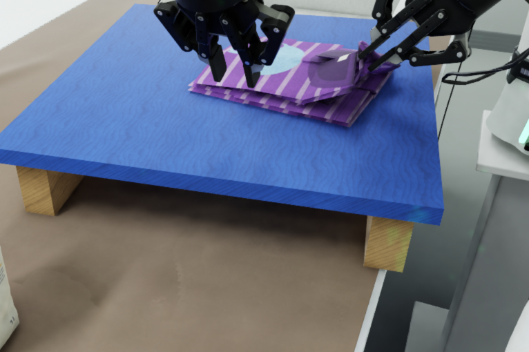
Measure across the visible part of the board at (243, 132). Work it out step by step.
True size ≈ 48.3 cm
Opposite edges: (35, 99), (439, 164)
Size in the image = sqrt((439 - 35)^2 + (164 - 99)^2) = 409 px
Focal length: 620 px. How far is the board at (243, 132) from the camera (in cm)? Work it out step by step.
Distance from the camera = focal length * true size / size in the image = 620 * 48.3 / 409 = 73.2 cm
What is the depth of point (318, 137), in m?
0.693
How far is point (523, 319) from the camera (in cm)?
27.7
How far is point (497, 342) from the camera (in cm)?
127.1
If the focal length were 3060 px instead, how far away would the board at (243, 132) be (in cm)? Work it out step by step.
Distance from the camera = focal length * true size / size in the image = 3060 * 48.3 / 409 = 361.4 cm
